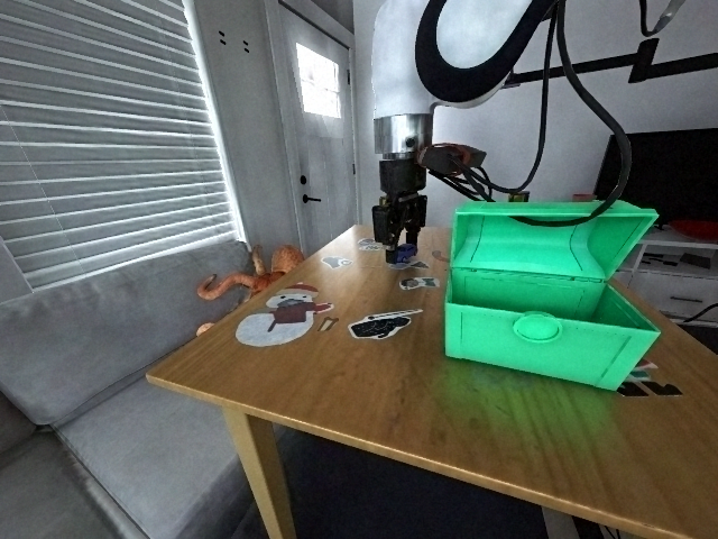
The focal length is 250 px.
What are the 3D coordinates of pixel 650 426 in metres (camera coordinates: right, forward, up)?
(0.198, 0.172, -0.107)

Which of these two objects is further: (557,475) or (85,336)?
(85,336)

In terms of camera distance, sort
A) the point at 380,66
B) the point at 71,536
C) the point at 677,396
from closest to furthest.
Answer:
the point at 677,396 → the point at 380,66 → the point at 71,536

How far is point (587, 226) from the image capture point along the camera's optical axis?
0.774 ft

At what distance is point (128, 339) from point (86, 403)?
0.224 meters

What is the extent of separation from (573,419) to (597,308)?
0.115 metres

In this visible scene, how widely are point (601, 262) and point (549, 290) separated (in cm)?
4.9

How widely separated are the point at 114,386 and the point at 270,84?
5.608ft

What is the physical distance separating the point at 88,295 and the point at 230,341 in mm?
909

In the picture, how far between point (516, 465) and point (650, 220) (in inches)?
7.65

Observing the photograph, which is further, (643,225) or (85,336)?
(85,336)

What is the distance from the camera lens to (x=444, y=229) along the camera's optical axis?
66.1 centimetres

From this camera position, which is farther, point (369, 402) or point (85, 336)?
point (85, 336)

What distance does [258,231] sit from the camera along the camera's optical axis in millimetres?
1619

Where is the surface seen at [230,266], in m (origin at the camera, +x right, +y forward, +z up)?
(-0.633, 1.243, 0.014)

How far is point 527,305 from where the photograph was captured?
0.849 ft

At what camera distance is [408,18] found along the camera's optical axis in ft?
0.971

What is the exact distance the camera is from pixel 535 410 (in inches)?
7.35

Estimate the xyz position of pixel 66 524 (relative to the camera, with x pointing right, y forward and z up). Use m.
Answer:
(-0.644, 0.556, -0.563)

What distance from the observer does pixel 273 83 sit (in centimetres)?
155.8

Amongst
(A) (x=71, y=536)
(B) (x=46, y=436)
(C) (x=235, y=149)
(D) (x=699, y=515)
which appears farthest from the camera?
(C) (x=235, y=149)

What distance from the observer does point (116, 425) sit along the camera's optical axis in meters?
0.764

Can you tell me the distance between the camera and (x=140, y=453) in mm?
685
